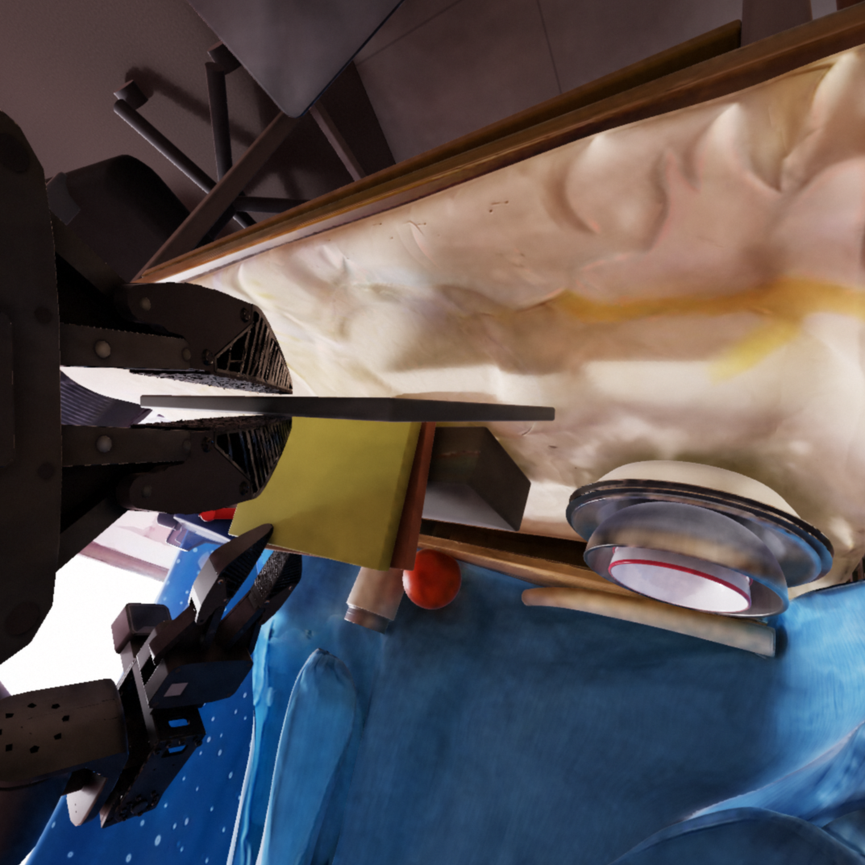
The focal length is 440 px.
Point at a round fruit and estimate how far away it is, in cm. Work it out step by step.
Position in the image: (434, 567)
Endpoints: (416, 604), (448, 555)
Size in pixels = √((448 − 416)² + (604 − 555)²) = 59 px
Physical size ≈ 6.7 cm
Depth = focal length × physical size / size in pixels = 440 × 6.7 / 59 = 50.0 cm
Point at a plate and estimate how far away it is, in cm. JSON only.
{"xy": [738, 485], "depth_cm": 26.1}
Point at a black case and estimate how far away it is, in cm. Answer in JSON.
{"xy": [472, 496], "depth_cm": 34.8}
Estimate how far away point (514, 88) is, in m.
0.788
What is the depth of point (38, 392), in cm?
6.6
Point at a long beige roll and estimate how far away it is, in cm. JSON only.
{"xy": [767, 639], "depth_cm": 33.3}
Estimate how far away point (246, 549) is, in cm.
37.6
